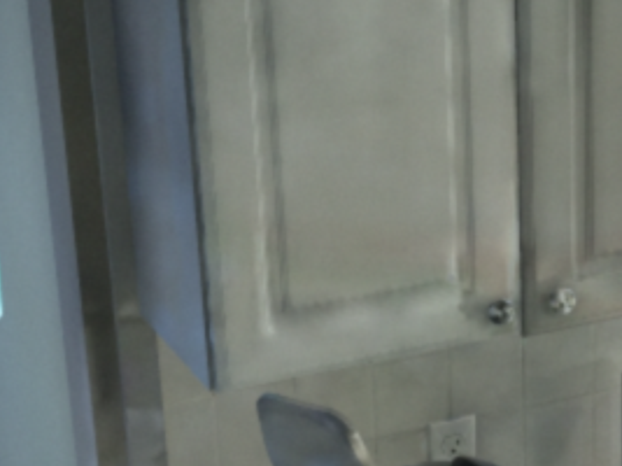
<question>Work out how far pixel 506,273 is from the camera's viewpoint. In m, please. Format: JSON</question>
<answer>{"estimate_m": 2.15}</answer>
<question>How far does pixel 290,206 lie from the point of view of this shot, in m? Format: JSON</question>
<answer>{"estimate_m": 2.03}</answer>
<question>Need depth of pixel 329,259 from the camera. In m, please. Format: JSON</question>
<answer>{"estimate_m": 2.06}</answer>
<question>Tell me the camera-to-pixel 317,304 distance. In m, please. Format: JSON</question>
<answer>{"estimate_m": 2.07}</answer>
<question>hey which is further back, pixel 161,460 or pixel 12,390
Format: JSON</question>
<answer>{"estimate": "pixel 12,390"}</answer>
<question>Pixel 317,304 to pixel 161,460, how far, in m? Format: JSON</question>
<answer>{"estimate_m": 0.43}</answer>
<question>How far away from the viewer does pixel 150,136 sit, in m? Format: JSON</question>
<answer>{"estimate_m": 2.13}</answer>
